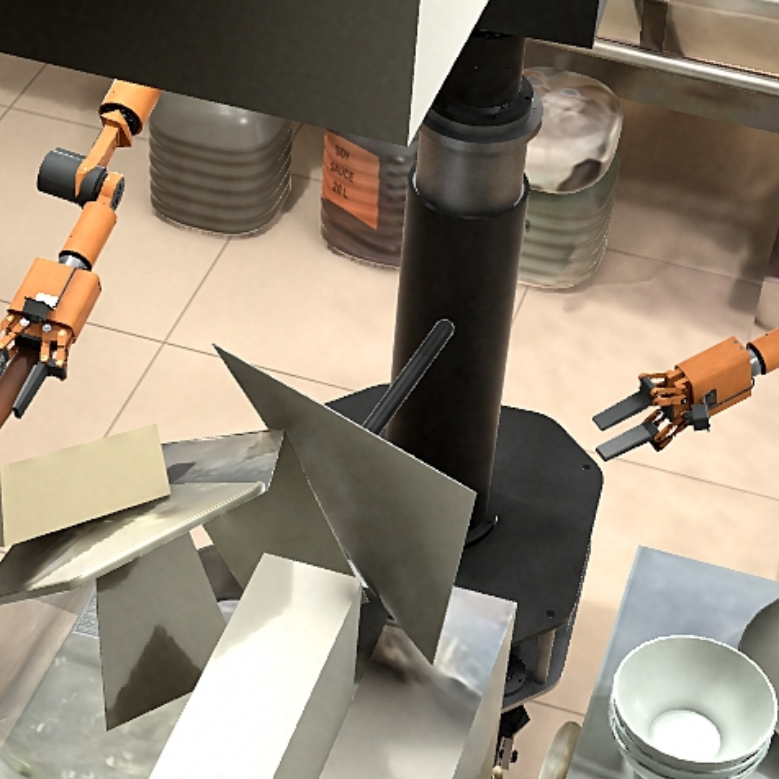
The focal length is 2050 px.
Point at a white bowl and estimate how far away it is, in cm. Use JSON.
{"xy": [661, 688], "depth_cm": 217.4}
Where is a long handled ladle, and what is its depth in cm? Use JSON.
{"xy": [434, 337], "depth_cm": 258.0}
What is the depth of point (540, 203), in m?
3.901
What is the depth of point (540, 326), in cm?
395.2
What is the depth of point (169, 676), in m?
2.171
